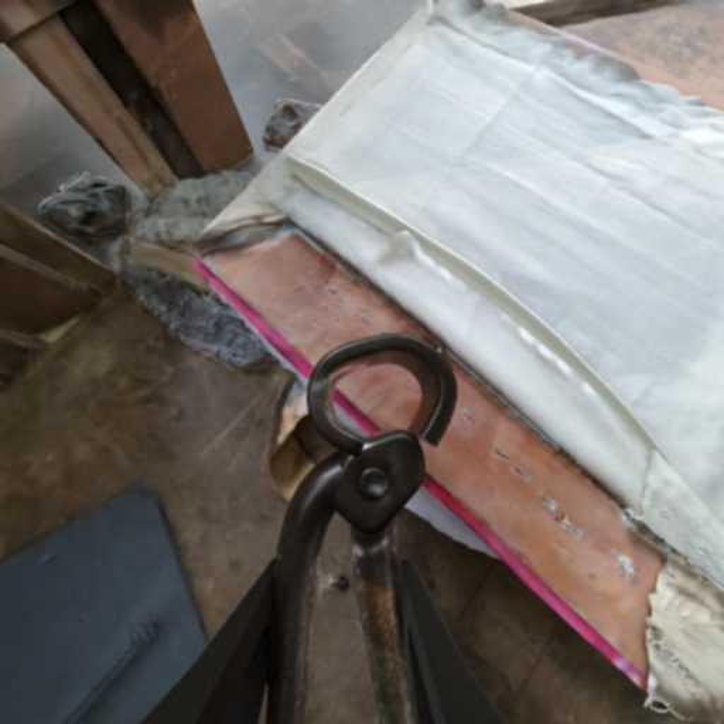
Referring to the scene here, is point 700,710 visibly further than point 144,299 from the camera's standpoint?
No

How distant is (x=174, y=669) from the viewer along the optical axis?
0.270 metres

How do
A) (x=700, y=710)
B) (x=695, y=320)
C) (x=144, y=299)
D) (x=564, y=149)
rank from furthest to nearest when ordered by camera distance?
(x=144, y=299) → (x=564, y=149) → (x=695, y=320) → (x=700, y=710)

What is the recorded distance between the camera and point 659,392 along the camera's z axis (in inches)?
7.30

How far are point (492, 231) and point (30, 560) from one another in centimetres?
61.0

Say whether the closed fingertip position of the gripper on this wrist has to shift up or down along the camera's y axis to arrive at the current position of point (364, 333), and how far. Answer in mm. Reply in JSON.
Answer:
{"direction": "up", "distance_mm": 96}

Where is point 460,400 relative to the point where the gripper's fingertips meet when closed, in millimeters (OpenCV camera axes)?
(82, -43, 102)

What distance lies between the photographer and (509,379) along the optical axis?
0.602 feet

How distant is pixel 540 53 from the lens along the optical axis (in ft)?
0.802

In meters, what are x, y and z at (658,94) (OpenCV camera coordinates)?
(0.283, -0.256, 0.236)

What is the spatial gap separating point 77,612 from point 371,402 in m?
0.420

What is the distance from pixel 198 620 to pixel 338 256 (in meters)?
0.422

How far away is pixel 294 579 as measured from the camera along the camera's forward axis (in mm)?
71

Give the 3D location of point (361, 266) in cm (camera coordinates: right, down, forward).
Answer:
(-0.1, -7.8, 20.2)

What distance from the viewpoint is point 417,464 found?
0.079m

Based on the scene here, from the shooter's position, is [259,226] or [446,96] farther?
[446,96]

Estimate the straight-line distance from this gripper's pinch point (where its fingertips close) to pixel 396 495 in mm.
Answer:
37

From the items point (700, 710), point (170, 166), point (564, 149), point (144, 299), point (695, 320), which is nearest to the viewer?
point (700, 710)

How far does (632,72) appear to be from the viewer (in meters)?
0.242

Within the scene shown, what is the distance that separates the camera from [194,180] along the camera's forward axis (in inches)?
13.77

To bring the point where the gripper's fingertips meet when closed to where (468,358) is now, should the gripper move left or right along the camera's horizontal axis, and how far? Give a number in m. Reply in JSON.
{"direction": "right", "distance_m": 0.087}

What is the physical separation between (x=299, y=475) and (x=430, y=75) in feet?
1.489

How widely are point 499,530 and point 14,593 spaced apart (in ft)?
1.712

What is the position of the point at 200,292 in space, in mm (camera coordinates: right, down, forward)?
(-218, -94, 334)

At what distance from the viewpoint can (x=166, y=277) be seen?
0.323 meters

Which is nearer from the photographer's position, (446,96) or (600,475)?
(600,475)

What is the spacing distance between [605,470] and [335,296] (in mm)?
233
